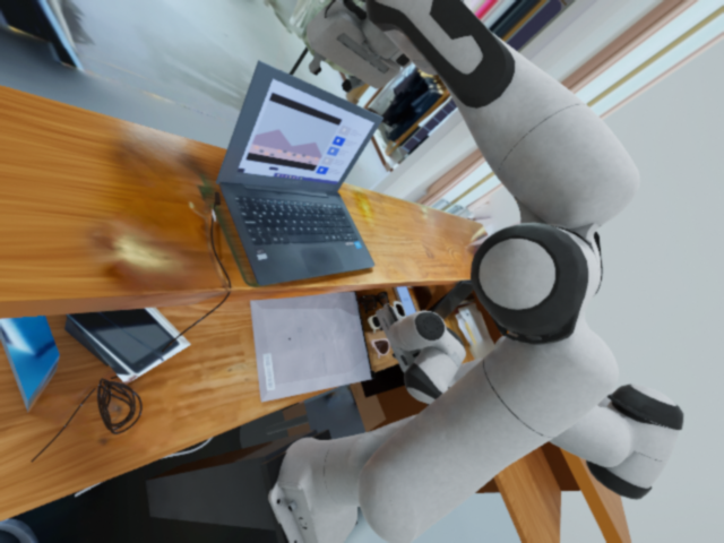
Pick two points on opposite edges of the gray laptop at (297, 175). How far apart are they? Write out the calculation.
Physical span ≈ 36.2 cm
Endpoints: (291, 280), (304, 80)
Apparent span = sqrt((304 - 291)^2 + (280 - 80)^2) = 200 px
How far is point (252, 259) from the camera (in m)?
0.54
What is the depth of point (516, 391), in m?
0.32
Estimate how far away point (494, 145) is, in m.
0.35
